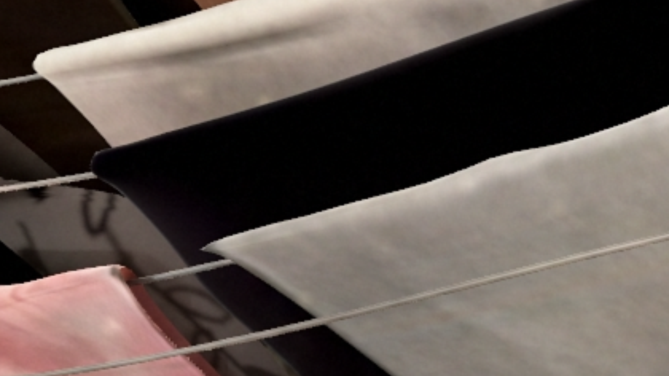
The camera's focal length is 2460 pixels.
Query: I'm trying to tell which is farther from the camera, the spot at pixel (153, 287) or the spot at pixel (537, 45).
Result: the spot at pixel (153, 287)
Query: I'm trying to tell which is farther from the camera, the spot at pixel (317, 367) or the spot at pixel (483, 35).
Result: the spot at pixel (317, 367)
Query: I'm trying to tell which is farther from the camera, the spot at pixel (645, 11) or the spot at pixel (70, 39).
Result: the spot at pixel (70, 39)
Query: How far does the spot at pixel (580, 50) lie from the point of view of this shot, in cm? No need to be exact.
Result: around 85 cm
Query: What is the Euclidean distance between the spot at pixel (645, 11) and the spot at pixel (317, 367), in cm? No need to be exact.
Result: around 31 cm
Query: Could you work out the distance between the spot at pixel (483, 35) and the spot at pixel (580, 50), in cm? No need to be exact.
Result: around 5 cm
